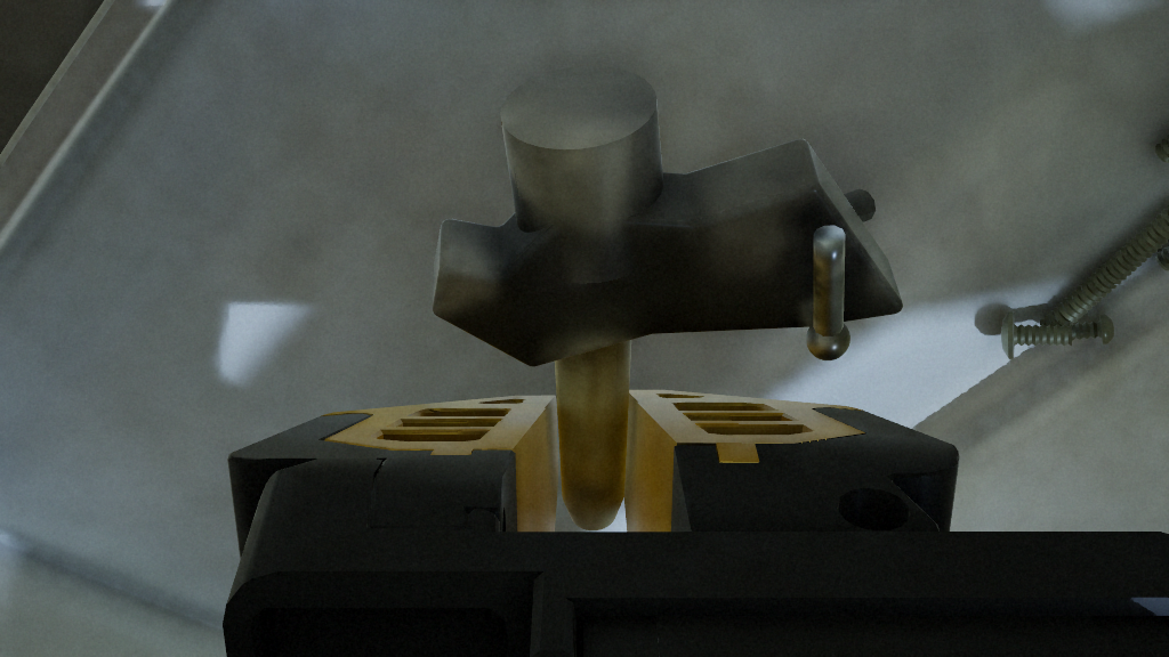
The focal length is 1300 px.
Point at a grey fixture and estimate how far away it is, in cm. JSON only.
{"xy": [610, 235], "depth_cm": 13.6}
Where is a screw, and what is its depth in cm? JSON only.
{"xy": [1010, 340], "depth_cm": 21.1}
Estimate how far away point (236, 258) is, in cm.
20.9
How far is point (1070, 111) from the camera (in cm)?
19.0
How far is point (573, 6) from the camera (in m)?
0.18
